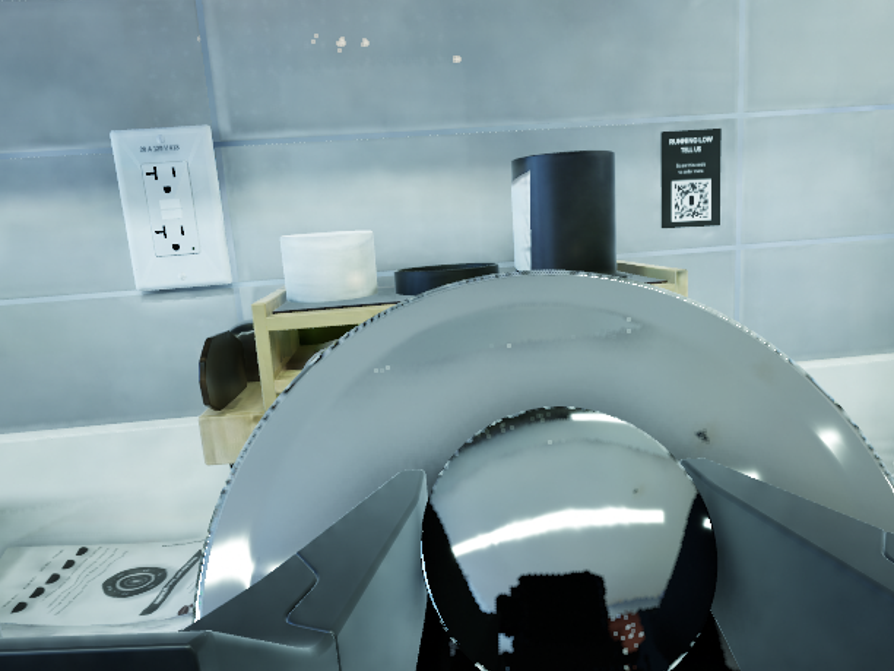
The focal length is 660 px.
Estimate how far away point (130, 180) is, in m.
0.476
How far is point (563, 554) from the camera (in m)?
0.090
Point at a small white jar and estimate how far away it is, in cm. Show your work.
Pixel: (345, 265)
Opposite edges: (283, 270), (375, 262)
Span in pixels = √((375 − 283)² + (270 − 262)²) = 92 px
Actual span ≈ 6.0 cm
Distance from the camera = focal length × actual span ÷ span in pixels = 660 × 6.0 ÷ 92 = 43.0 cm
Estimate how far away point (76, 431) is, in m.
0.502
